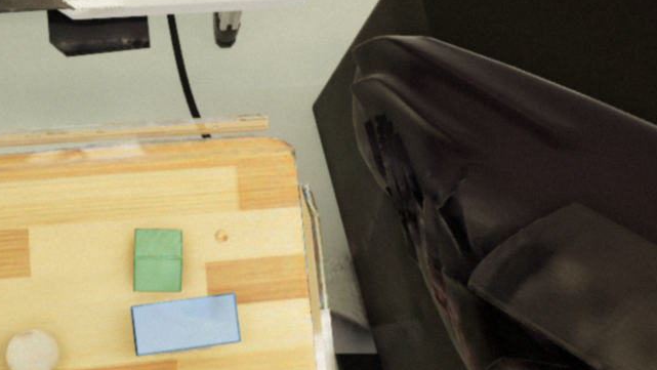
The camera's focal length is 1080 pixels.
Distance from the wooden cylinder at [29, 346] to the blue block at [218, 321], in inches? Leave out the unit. 4.5
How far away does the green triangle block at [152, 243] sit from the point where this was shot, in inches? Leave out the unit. 26.4
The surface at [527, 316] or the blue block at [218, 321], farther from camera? surface at [527, 316]
